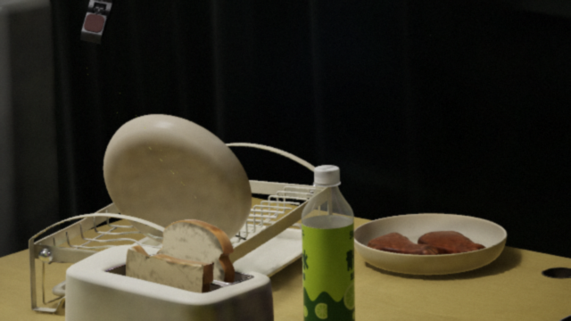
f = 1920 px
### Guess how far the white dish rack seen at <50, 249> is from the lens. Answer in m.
Roughly 2.46 m from the viewpoint.

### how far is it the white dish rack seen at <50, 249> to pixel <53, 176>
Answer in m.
About 1.18 m apart.

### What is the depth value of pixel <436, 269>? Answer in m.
Around 2.57 m.

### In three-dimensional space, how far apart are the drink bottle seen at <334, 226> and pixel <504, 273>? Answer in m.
Roughly 0.39 m.

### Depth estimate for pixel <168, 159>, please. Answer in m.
The camera is 2.50 m from pixel <168, 159>.

